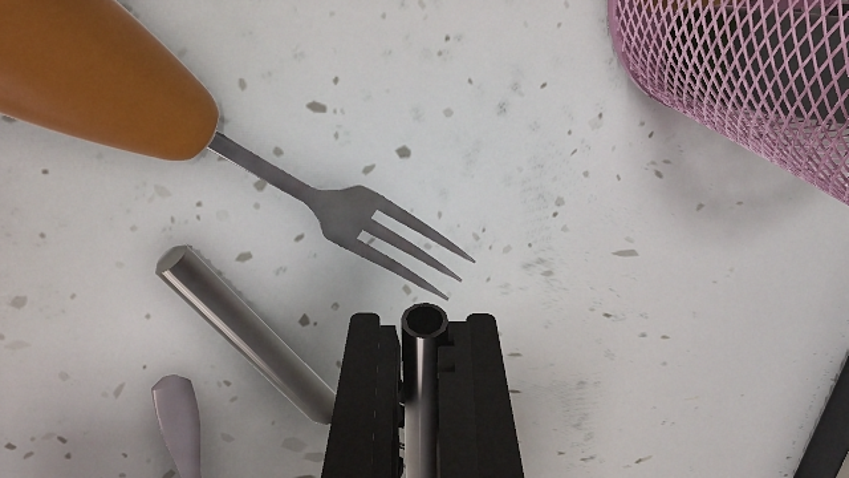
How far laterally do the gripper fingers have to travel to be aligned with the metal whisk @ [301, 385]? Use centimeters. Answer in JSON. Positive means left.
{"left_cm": 3}
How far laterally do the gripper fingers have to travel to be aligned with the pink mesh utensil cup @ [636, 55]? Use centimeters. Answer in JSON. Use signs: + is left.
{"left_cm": -6}
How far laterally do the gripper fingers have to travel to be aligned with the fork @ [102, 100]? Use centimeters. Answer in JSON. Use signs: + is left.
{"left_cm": 6}
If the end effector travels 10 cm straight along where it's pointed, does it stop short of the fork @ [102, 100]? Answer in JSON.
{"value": false}
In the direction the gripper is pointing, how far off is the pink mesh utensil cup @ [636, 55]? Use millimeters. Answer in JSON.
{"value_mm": 117}
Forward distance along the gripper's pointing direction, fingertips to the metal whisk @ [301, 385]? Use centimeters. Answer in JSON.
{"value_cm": 6}
